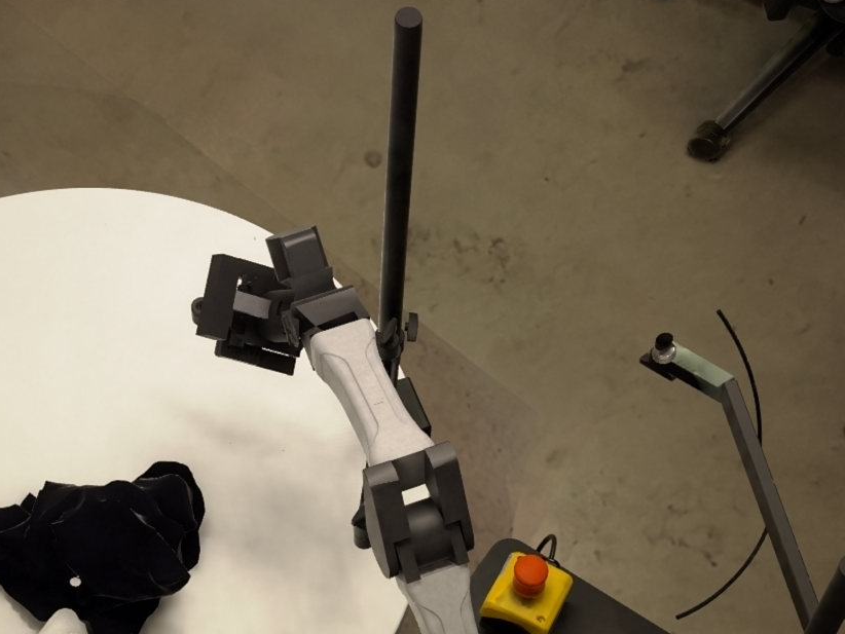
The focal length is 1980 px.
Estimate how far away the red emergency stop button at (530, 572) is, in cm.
225.0
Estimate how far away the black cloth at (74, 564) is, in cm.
233.6
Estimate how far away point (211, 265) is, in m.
2.15
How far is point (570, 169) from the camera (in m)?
3.60
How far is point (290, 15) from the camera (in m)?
3.81
